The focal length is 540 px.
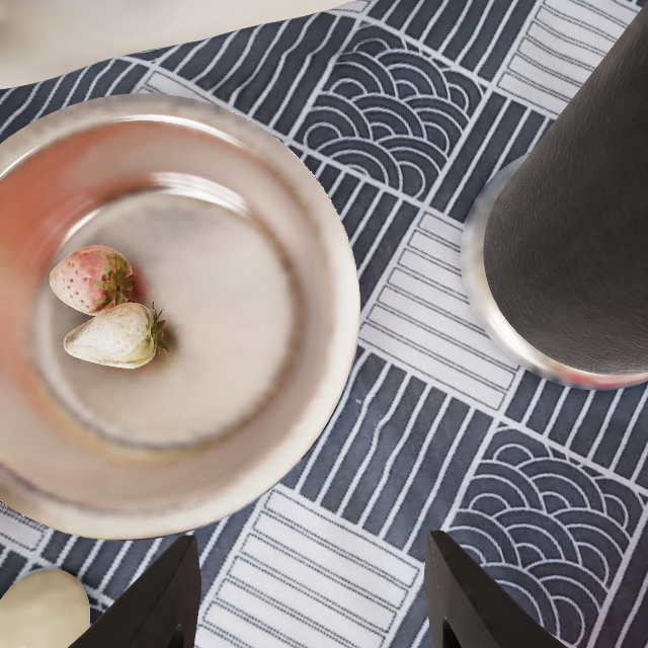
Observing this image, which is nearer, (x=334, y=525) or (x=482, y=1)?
(x=334, y=525)

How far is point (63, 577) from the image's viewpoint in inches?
9.15

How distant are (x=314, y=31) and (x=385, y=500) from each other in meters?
0.236

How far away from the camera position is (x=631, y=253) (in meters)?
0.147

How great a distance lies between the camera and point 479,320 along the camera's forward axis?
255 mm

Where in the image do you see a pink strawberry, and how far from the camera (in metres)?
(96, 288), 0.230 metres

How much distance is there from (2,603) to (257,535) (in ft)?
0.358

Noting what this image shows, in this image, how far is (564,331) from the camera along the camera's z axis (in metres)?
0.208

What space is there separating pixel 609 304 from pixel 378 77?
0.560 feet

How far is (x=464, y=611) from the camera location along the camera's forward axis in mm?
79

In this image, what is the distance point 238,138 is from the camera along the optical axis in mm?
224

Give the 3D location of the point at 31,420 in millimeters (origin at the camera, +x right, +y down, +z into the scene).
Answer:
(-126, 42, 232)

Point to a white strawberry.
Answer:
[135, 336]

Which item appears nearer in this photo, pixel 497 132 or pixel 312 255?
pixel 312 255

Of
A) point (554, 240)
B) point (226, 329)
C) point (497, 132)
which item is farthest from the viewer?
point (497, 132)

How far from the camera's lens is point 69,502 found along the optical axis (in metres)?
0.200

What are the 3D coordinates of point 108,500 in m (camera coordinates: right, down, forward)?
(-0.082, 0.067, 0.206)

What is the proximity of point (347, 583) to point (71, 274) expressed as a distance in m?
0.178

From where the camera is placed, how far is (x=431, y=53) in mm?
277
